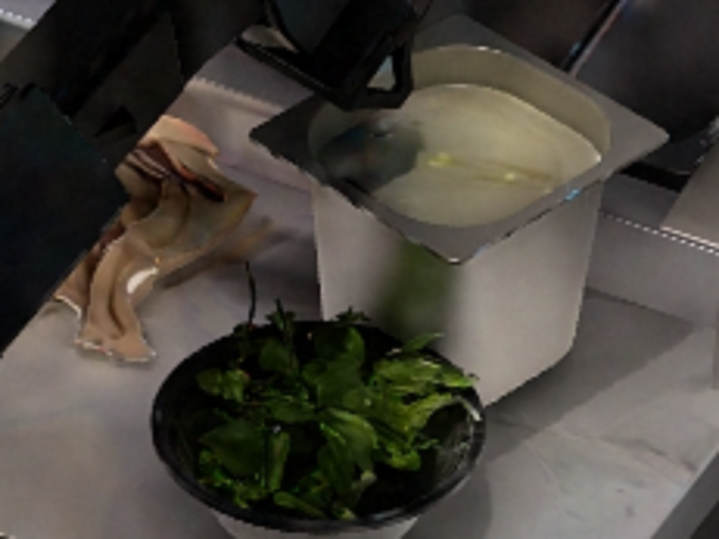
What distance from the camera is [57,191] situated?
2.92 m

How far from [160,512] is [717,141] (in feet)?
1.33

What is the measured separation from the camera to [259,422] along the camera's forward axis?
10.279ft

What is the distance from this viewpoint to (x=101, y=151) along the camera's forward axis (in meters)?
3.00

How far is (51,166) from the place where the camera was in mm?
2925

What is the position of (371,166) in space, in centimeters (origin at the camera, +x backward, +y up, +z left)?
(-321.6, 5.6, -0.7)

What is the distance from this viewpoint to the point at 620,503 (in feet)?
10.46

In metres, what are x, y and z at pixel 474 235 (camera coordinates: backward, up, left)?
(-3.132, 0.018, -0.061)

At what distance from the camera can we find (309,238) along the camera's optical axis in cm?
336.8

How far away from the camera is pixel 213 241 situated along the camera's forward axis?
3.34 metres

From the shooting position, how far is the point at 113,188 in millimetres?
2944

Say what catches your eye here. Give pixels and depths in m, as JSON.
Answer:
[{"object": "steel pan", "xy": [515, 213], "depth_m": 3.150}, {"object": "green leafy greens", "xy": [297, 496], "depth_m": 3.148}]
